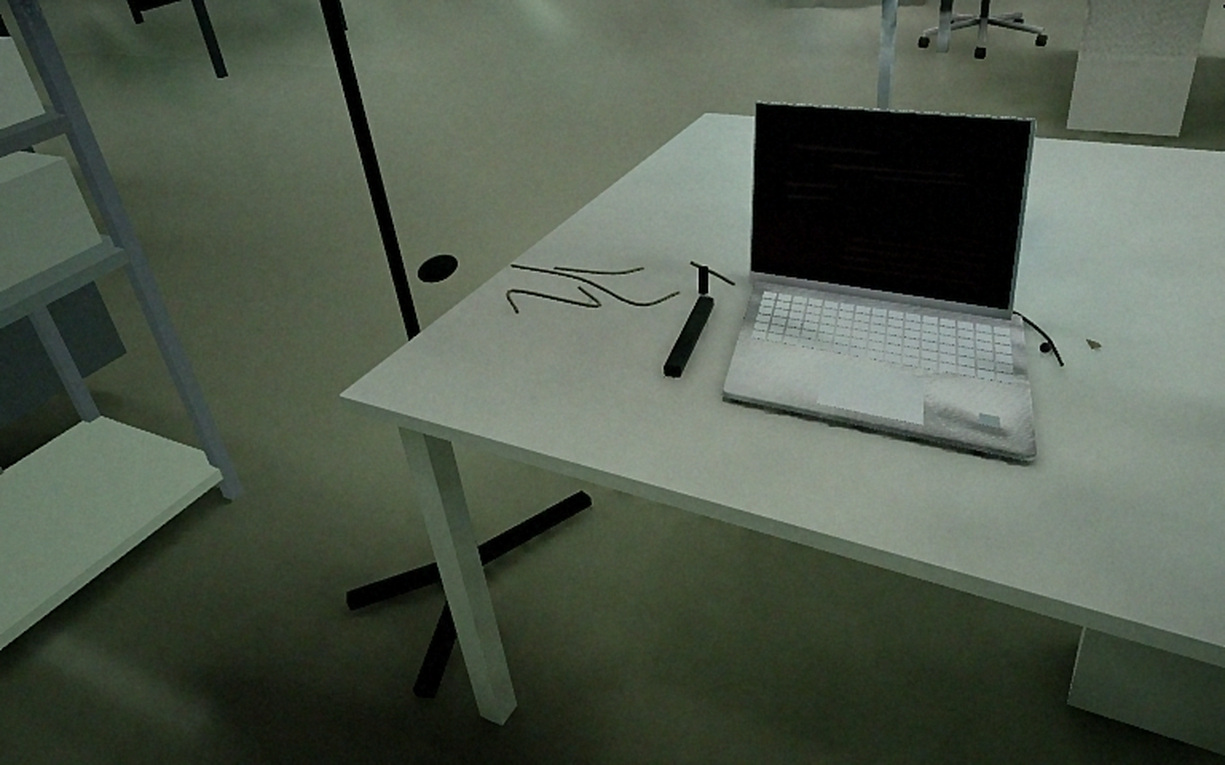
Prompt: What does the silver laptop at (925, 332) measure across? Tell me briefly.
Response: I'd say 0.4 m.

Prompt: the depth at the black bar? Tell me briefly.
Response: The black bar sits about 1.3 m away.

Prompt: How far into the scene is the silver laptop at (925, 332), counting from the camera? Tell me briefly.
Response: Roughly 1.3 m from the viewpoint.

